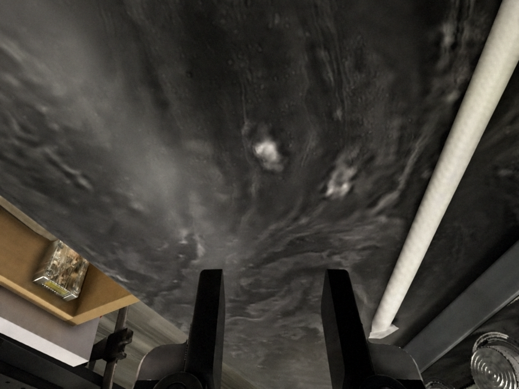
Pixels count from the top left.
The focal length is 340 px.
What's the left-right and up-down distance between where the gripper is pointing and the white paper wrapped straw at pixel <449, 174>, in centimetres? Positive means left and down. [-7.7, -2.3]
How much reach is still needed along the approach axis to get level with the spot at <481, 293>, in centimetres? 5.4
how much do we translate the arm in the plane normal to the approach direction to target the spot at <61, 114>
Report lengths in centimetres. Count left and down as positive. [7.3, -5.4]
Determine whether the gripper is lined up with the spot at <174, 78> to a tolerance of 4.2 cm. No.
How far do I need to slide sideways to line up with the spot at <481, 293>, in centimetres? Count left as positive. -12.6
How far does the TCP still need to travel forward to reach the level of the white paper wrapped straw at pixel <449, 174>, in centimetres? 4.2
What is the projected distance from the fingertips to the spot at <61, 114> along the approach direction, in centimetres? 2.8
